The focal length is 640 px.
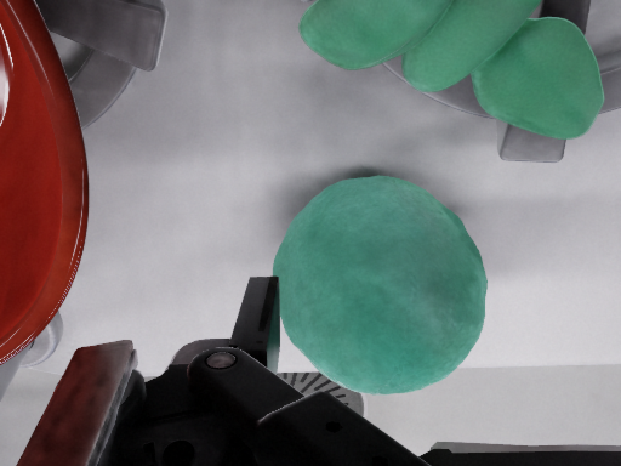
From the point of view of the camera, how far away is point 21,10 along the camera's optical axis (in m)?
0.11

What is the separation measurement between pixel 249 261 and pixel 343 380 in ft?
0.22

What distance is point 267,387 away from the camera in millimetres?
105

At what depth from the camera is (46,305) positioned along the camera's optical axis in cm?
14.7

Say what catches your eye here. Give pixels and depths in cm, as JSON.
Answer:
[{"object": "green ball", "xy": [364, 293], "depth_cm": 17.4}]

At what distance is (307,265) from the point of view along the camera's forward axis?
0.18 m

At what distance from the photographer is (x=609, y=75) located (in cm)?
17.9

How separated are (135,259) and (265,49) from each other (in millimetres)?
96

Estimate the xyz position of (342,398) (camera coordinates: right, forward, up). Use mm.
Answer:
(45, 905, -233)

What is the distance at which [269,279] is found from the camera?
0.496ft

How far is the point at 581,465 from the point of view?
93mm

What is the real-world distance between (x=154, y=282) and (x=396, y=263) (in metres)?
0.11

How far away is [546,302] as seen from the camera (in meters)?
0.24

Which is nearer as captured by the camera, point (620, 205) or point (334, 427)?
point (334, 427)

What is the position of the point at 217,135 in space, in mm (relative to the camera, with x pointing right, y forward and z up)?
(-30, 209, 32)

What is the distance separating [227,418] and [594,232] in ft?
0.54

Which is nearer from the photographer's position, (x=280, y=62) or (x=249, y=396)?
(x=249, y=396)

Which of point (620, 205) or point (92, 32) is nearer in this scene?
point (92, 32)
